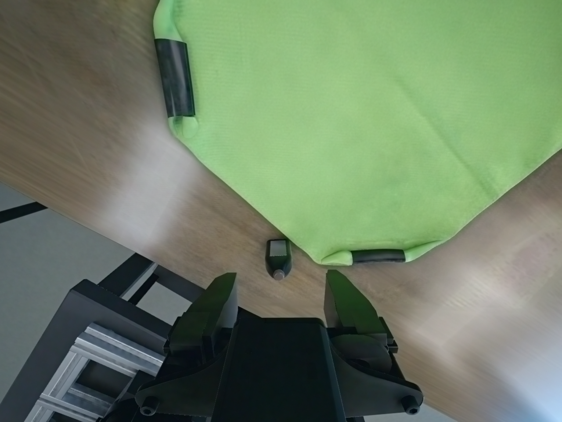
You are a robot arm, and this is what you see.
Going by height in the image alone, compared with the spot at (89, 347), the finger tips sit higher.
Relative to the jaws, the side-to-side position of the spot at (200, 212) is 7.0 cm to the left.
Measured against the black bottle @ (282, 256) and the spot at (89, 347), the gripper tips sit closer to the black bottle @ (282, 256).
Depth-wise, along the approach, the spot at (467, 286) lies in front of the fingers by 7.2 cm.
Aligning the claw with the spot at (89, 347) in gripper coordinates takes 18.9 cm to the left and 11.4 cm down.
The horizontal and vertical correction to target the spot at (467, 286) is 18.6 cm to the right and 5.8 cm down.
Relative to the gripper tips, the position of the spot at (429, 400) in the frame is lower.
